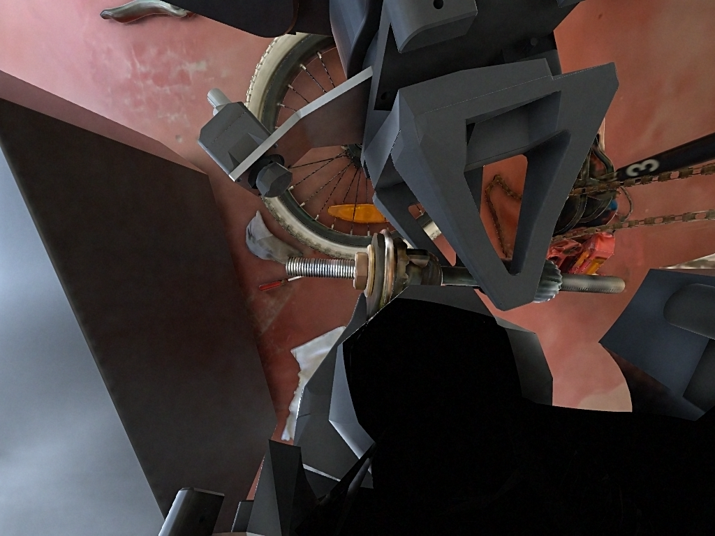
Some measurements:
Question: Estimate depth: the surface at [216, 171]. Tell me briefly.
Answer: Depth: 371 millimetres.

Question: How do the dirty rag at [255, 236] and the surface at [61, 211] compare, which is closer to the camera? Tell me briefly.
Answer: The surface at [61, 211] sits closer.

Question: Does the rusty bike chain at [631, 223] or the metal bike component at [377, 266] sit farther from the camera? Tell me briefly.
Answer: That would be the rusty bike chain.

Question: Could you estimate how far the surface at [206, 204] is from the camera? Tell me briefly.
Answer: 324 millimetres, roughly.

